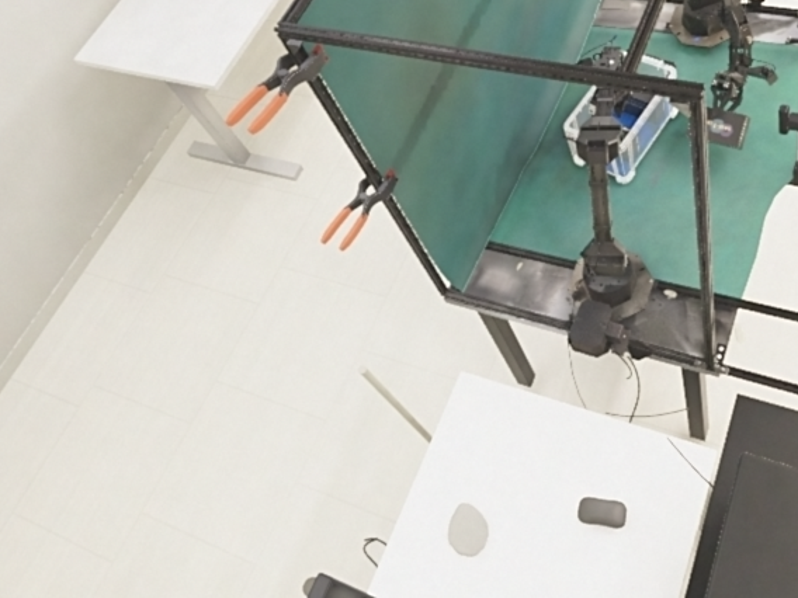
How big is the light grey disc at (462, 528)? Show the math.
Physical size ≈ 9.9 cm
Endpoints: (448, 523), (488, 537)
Size in the image = √((488 - 448)² + (537 - 523)²) = 42 px
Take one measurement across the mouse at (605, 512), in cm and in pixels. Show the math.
Physical size ≈ 10.9 cm
Endpoints: (577, 508), (626, 516)
Size in the image = √((626 - 577)² + (516 - 508)²) = 50 px
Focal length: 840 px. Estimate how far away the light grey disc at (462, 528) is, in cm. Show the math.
Distance = focal length × physical size / size in the image = 840 × 9.9 / 42 = 198.0 cm
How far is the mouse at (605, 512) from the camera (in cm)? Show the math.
Distance = focal length × physical size / size in the image = 840 × 10.9 / 50 = 183.1 cm
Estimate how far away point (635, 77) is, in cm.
119.0
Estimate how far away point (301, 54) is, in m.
1.485
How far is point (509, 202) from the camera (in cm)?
236.6
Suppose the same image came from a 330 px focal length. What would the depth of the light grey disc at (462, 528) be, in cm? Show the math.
Distance = focal length × physical size / size in the image = 330 × 9.9 / 42 = 77.8 cm
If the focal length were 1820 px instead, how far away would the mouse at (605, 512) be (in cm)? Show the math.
Distance = focal length × physical size / size in the image = 1820 × 10.9 / 50 = 396.8 cm
